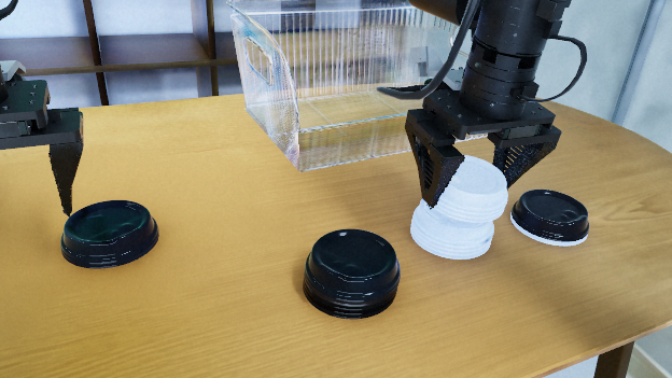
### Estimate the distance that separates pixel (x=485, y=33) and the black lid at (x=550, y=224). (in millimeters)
~222 mm.

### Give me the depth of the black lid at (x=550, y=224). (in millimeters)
~529 mm.

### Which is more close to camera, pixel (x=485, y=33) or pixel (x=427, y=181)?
Pixel (x=485, y=33).

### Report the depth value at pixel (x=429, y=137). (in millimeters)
~442 mm.

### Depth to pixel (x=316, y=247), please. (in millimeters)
~451 mm.

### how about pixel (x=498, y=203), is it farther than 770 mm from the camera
Nope.

